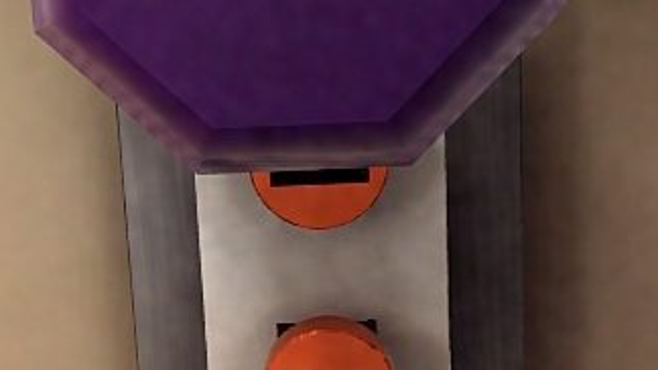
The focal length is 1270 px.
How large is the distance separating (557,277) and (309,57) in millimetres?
141

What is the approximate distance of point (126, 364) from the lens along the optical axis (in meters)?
0.192

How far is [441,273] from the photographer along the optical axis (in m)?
0.165

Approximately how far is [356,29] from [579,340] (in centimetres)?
14.6

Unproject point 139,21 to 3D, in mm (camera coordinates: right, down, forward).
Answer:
(-8, -7, 53)

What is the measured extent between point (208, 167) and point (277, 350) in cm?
10.4

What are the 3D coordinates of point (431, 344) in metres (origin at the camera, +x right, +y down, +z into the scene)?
(0.013, 0.021, 0.168)

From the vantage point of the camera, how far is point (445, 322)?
167mm

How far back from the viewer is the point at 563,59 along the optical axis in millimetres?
181

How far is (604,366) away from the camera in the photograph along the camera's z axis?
19.3cm

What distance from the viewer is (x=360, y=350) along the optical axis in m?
0.159

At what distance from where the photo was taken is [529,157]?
0.185m

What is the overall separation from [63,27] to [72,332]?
0.465 feet

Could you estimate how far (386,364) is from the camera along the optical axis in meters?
0.160

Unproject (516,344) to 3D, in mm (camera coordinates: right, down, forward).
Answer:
(27, 23, 184)

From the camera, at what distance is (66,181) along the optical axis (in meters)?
0.185
